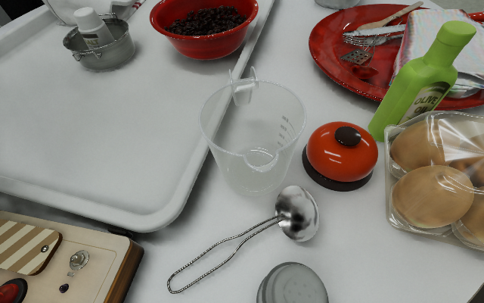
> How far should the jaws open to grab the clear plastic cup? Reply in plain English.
I'd put it at 0.084 metres.
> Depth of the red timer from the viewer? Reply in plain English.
The red timer sits about 0.212 metres away.
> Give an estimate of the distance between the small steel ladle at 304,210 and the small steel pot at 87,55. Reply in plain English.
~0.370 metres
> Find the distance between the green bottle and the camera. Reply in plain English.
It's 0.197 metres away.
